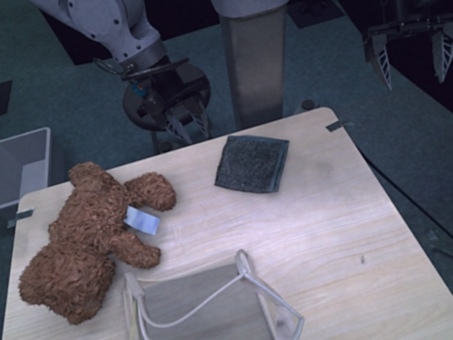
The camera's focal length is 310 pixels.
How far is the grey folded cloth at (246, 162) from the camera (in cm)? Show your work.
Real size ≈ 14.9 cm
Edges: (220, 159), (283, 168)
Apparent size = √((283 − 220)² + (168 − 159)²) = 64 px
Distance from the camera = focal length × real size ÷ apparent size = 310 × 14.9 ÷ 64 = 72.2 cm
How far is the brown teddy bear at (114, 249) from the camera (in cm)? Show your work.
Real size ≈ 21.1 cm
Edges: (54, 220), (152, 267)
Apparent size = √((152 − 54)² + (267 − 220)²) = 109 px
Distance from the camera = focal length × real size ÷ apparent size = 310 × 21.1 ÷ 109 = 60.0 cm
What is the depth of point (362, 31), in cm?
186.4
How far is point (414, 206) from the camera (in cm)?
125.6
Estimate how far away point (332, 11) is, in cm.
202.8
